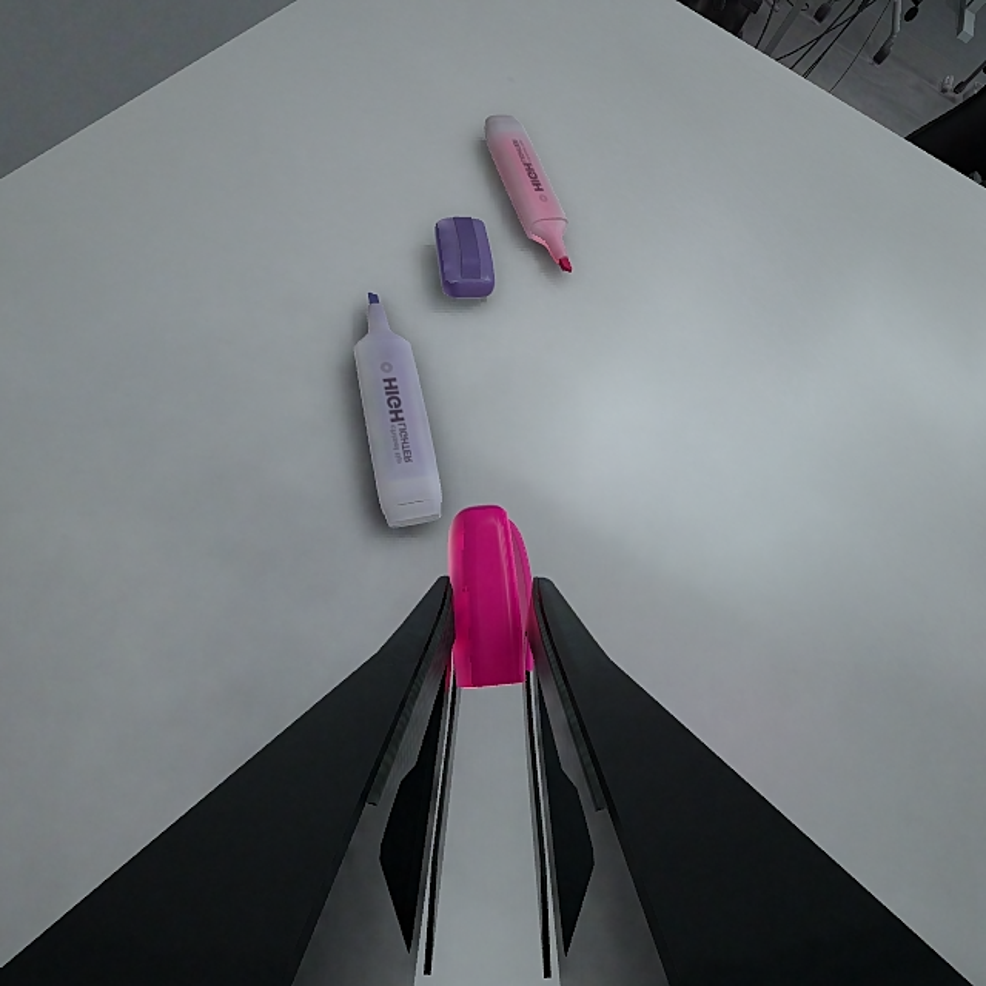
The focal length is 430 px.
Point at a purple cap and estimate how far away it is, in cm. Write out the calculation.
Location: (467, 273)
Endpoints: (459, 217), (470, 298)
Apparent size = √((470 - 459)² + (298 - 217)²) = 82 px
Physical size ≈ 3.9 cm
Depth = focal length × physical size / apparent size = 430 × 3.9 / 82 = 20.5 cm
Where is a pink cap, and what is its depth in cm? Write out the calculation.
Location: (479, 623)
Endpoints: (487, 505), (494, 686)
Apparent size = √((494 - 487)² + (686 - 505)²) = 181 px
Physical size ≈ 3.6 cm
Depth = focal length × physical size / apparent size = 430 × 3.6 / 181 = 8.6 cm
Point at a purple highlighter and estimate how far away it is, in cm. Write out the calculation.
Location: (398, 410)
Endpoints: (363, 413), (423, 403)
Apparent size = √((423 - 363)² + (413 - 403)²) = 61 px
Physical size ≈ 2.4 cm
Depth = focal length × physical size / apparent size = 430 × 2.4 / 61 = 16.9 cm
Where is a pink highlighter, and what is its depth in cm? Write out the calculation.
Location: (526, 173)
Endpoints: (511, 202), (551, 184)
Apparent size = √((551 - 511)² + (202 - 184)²) = 44 px
Physical size ≈ 2.4 cm
Depth = focal length × physical size / apparent size = 430 × 2.4 / 44 = 23.5 cm
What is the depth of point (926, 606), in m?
0.21
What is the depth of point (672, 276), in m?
0.25
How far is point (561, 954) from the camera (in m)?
0.07
